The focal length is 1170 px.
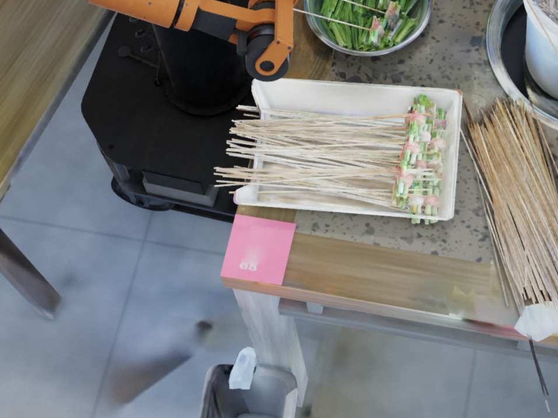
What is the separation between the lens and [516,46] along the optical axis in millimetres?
2078

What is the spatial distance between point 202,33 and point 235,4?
0.380 metres

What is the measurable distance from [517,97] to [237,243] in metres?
0.534

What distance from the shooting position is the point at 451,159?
6.144ft

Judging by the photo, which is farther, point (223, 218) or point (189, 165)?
point (223, 218)

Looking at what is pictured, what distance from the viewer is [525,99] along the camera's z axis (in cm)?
197.5

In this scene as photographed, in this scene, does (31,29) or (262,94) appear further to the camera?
(31,29)

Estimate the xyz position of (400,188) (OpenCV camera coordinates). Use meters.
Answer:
(0.190, -0.033, 1.826)

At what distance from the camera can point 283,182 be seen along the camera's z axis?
1.911 meters

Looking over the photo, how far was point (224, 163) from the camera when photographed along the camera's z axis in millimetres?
2383

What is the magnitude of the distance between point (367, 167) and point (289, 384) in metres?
0.571

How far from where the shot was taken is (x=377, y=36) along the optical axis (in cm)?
200.4

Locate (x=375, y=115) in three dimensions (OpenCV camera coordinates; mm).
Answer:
(159, -156, 1937)

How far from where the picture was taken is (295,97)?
197.6cm

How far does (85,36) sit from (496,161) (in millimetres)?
1034

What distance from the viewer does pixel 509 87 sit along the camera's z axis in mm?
1979

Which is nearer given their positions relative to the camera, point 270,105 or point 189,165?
point 270,105
